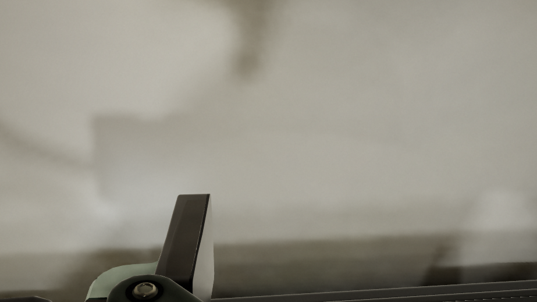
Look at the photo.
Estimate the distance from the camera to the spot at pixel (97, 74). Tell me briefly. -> I'd estimate 20.6 centimetres.
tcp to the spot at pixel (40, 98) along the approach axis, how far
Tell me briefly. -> Still 4.5 centimetres.
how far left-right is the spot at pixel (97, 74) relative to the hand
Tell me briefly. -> Estimate: 8.1 centimetres to the left.
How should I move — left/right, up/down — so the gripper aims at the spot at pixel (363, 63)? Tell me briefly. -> That's 0.1 centimetres to the left and 2.5 centimetres up.
